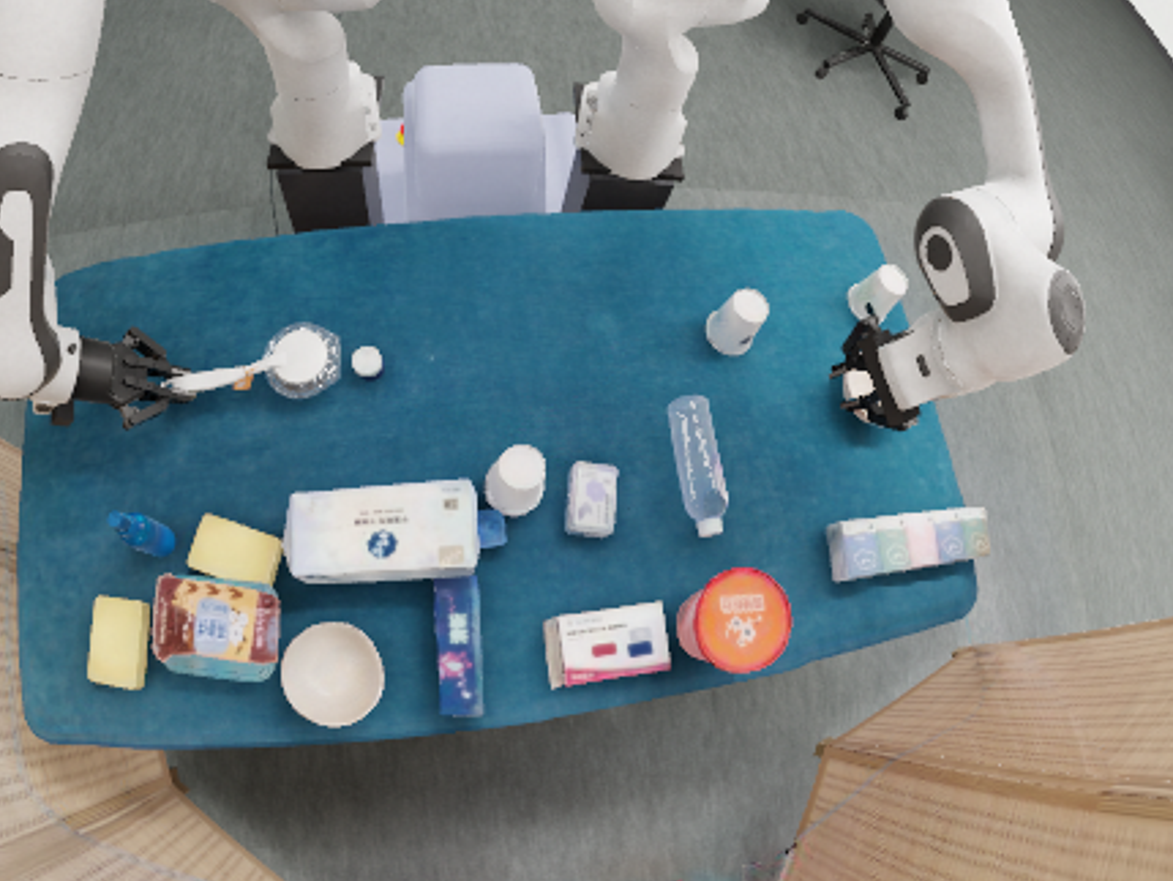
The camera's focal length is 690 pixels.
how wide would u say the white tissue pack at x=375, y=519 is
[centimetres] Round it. Roughly 11 cm.
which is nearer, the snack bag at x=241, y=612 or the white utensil The snack bag.
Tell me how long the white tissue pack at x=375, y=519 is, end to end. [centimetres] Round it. Roughly 26 cm.
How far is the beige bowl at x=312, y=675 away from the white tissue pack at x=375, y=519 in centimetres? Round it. Roughly 21 cm.
